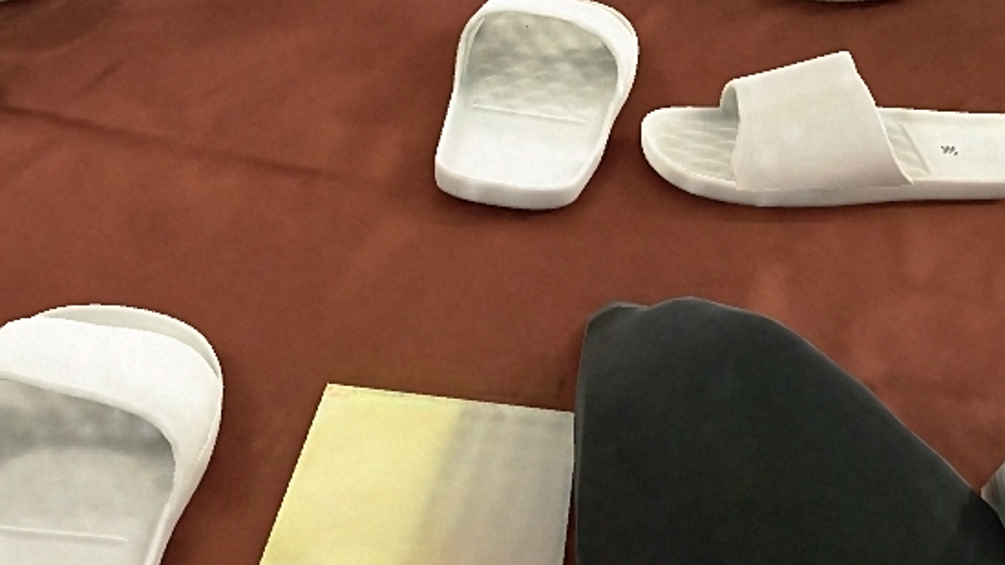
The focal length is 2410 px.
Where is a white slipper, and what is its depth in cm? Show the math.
Location: (810, 143)
Opposite edges: (860, 76), (865, 202)
Size in the image = sqrt((865 - 860)**2 + (202 - 76)**2) = 126 px
Physical size ~ 6.6 cm
Distance = focal length * physical size / size in the image = 2410 * 6.6 / 126 = 126.2 cm
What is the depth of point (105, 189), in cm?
121.0
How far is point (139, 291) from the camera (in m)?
1.120
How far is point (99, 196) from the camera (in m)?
1.203
